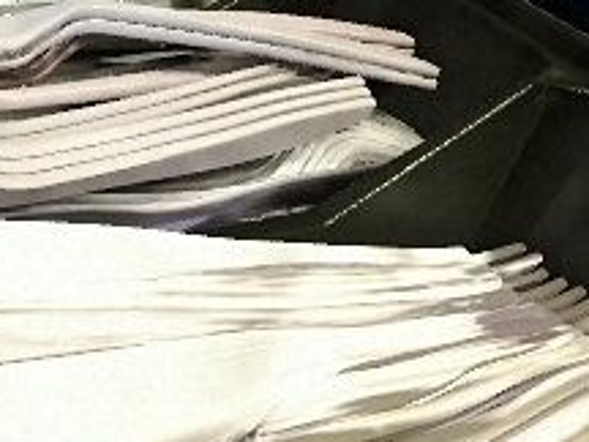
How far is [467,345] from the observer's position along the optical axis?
0.157 metres

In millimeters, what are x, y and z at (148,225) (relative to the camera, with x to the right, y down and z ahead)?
(-31, 1, 155)

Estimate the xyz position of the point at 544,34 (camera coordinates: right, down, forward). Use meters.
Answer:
(0.071, -0.054, 0.219)

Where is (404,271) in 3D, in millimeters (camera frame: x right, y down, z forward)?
(25, 12, 179)

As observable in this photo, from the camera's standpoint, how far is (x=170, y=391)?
107 millimetres

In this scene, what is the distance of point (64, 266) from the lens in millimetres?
115

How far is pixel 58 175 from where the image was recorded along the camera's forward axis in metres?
0.145

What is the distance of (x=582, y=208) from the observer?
0.211m

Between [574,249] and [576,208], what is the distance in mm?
11

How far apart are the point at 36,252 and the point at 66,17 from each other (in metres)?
0.082

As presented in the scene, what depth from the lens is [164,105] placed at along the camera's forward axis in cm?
17.9

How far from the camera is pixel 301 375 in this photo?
0.121 m

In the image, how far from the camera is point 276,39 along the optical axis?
197mm

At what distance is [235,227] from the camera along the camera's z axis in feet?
0.551

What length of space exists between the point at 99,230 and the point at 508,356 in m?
0.087

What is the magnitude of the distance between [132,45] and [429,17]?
9.7 centimetres

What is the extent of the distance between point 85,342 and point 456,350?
75 mm
